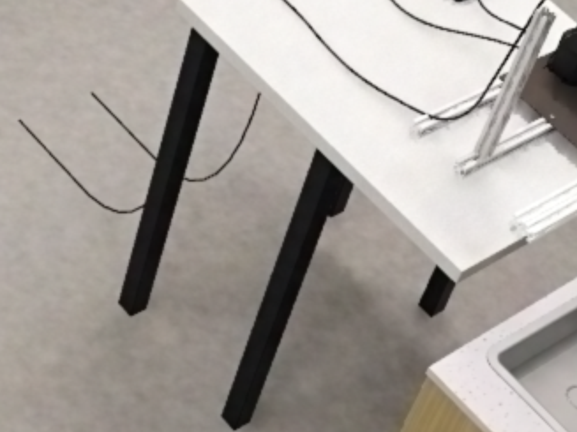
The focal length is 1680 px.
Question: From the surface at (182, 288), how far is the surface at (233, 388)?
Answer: That's roughly 0.28 meters.

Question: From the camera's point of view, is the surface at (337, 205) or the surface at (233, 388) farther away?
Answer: The surface at (337, 205) is further.

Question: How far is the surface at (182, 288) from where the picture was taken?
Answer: Roughly 2.86 meters.

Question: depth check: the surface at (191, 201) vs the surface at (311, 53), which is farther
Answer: The surface at (191, 201) is deeper.

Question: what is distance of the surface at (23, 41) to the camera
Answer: The camera is 3.18 meters from the surface at (23, 41).

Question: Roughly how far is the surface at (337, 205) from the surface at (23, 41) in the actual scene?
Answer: 0.68 meters or so.

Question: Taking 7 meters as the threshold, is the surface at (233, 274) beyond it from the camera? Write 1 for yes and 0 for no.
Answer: 0

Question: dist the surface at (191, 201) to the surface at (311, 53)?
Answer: About 0.73 meters apart.

